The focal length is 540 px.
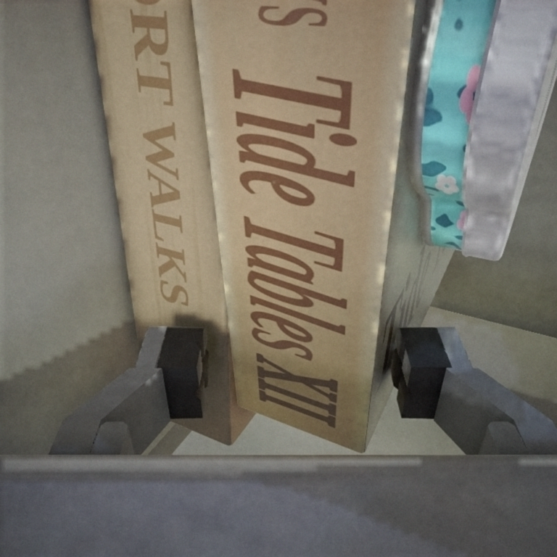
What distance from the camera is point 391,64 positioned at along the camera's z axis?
0.278ft

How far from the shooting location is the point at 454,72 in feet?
0.277

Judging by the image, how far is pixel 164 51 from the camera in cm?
11.3

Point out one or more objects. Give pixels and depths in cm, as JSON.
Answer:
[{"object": "flower-shaped box", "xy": [525, 83], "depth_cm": 8.0}]

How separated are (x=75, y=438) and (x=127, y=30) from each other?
8.5 centimetres

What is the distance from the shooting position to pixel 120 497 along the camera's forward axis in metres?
0.087

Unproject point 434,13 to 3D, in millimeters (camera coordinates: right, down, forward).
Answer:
(24, -41, 83)

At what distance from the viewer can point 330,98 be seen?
93 mm

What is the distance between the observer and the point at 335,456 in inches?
3.76

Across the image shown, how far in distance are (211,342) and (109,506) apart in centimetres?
6.6

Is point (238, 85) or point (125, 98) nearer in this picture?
point (238, 85)

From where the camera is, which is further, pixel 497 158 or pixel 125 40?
pixel 125 40

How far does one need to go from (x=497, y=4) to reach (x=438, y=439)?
10.57 inches

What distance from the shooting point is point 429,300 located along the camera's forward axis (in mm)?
188

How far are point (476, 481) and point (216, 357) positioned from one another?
79 millimetres

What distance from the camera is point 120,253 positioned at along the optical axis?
0.147 metres

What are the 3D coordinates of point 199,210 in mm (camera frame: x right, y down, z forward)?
(-19, -16, 128)

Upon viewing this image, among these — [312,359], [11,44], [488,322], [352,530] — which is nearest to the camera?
[352,530]
